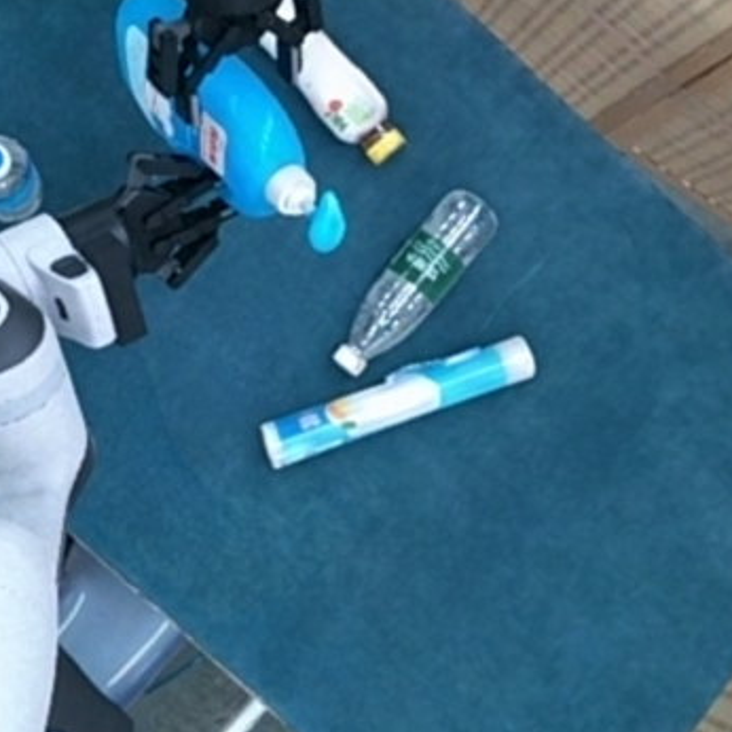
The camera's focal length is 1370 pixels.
Q1. Tell me the distance from the camera to the clear bottle located at (x=445, y=231).
1: 2 ft
2: 5 ft
3: 18 ft
4: 9 ft
A1. 2: 5 ft

Q2. How far away from the viewer does the white bottle located at (x=339, y=79) sit?
1: 7 ft
2: 3 ft
3: 5 ft
A2. 3: 5 ft

Q3. What's the length of the vector from the spot at pixel (x=286, y=589) to the white bottle located at (x=339, y=79)?
1: 2 ft
2: 1 ft
A3. 1: 2 ft

Q4. Kindly provide the distance between the spot at pixel (x=375, y=536) and the clear bottle located at (x=445, y=231).
1: 1 ft
2: 2 ft
A4. 1: 1 ft

Q5. Where along the depth axis is the spot at pixel (x=455, y=119), counting from the camera?
1: 10 ft
2: 5 ft
3: 3 ft
4: 1 ft
A5. 2: 5 ft

Q6. Check whether the spot at pixel (x=485, y=309) lies at a greater depth than the spot at pixel (x=682, y=64).
1: No
2: Yes
A6. 1: No

